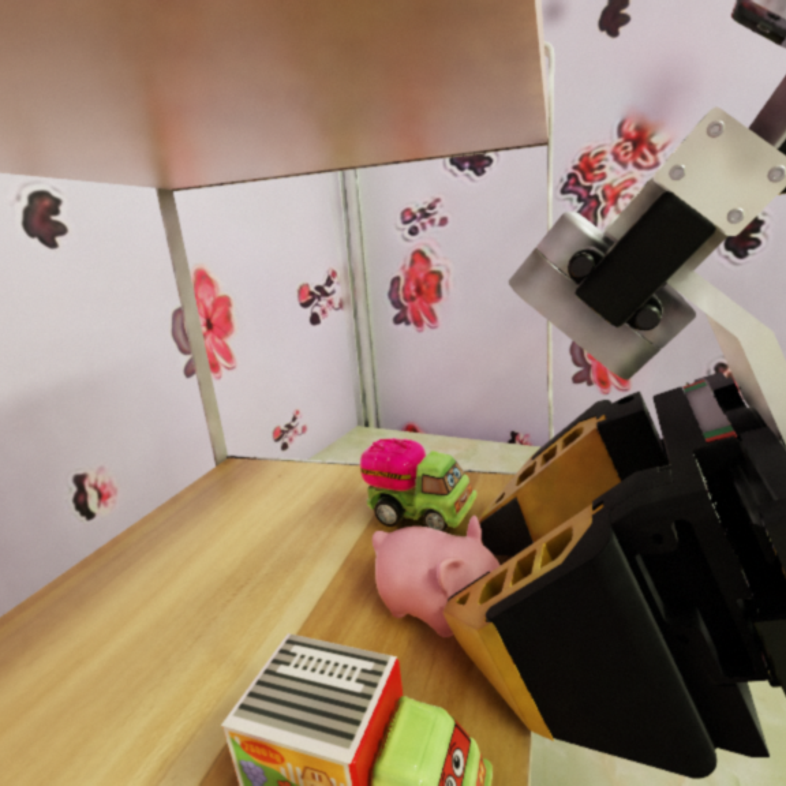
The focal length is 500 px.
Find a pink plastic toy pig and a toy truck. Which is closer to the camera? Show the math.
Pink plastic toy pig: pixel (407, 583), depth ≈ 16.5 cm
Toy truck: pixel (407, 487), depth ≈ 22.7 cm
Compare the depths: 16.5 < 22.7
Answer: pink plastic toy pig
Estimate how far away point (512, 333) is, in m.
0.706
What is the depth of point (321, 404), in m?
0.736
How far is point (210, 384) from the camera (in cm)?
31.1
